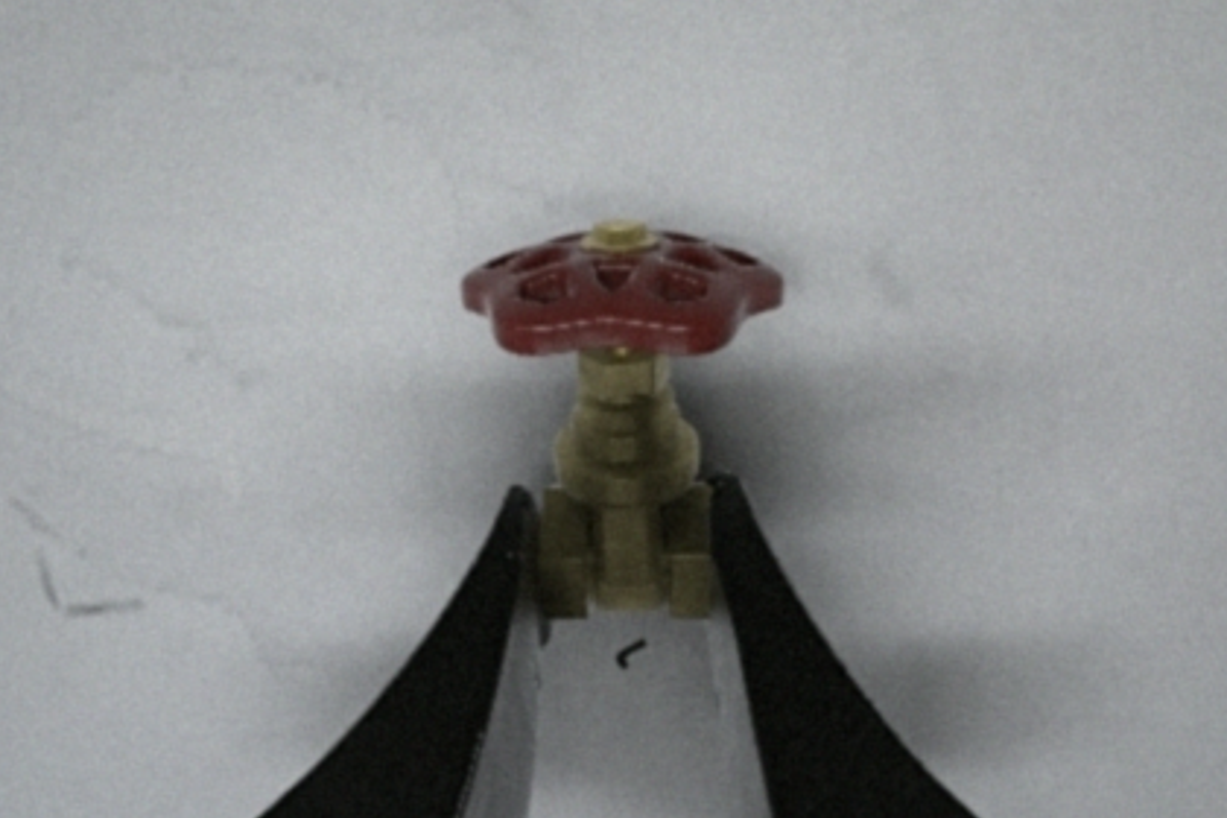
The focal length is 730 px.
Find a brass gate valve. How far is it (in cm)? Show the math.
Pixel: (600, 521)
Endpoints: (622, 219), (622, 613)
Apparent span = 613 - 219 = 394 px
Actual span: about 6.9 cm
Depth = focal length * actual span / apparent span = 730 * 6.9 / 394 = 12.8 cm
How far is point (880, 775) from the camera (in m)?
0.082
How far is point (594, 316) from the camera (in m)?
0.098
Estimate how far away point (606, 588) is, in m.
0.127
